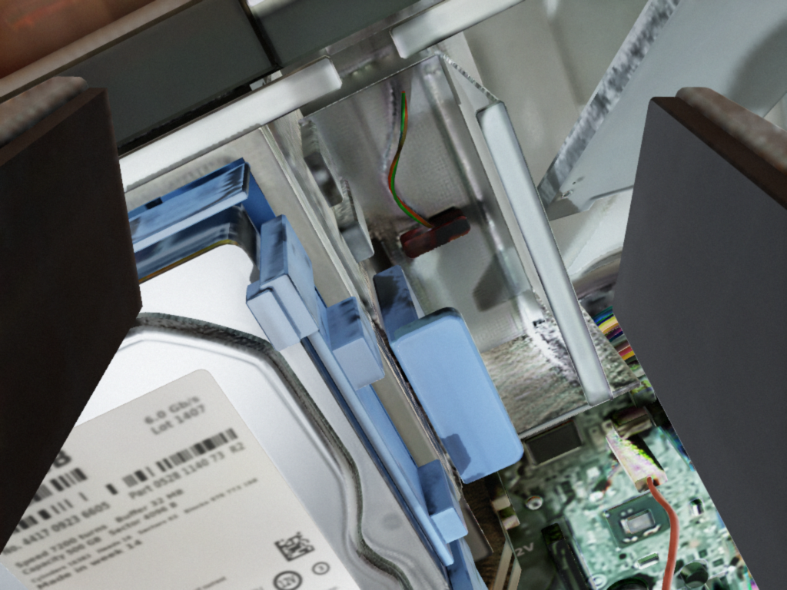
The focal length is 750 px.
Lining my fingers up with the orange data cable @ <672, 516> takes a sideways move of 10.4 cm to the right.
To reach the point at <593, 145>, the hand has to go right.
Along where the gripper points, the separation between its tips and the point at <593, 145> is 10.5 cm.
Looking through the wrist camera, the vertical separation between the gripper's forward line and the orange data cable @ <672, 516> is 16.8 cm down.
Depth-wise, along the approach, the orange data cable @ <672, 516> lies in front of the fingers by 11.6 cm.
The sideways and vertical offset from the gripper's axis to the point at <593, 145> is 5.5 cm to the right and 2.6 cm down.
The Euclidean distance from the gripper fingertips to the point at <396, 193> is 15.0 cm.
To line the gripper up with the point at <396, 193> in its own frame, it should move 0.3 cm to the right and 5.2 cm down.
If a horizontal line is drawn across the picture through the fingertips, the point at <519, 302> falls below it.
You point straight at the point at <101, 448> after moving 5.8 cm to the left and 6.7 cm down.
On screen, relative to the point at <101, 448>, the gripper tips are higher.
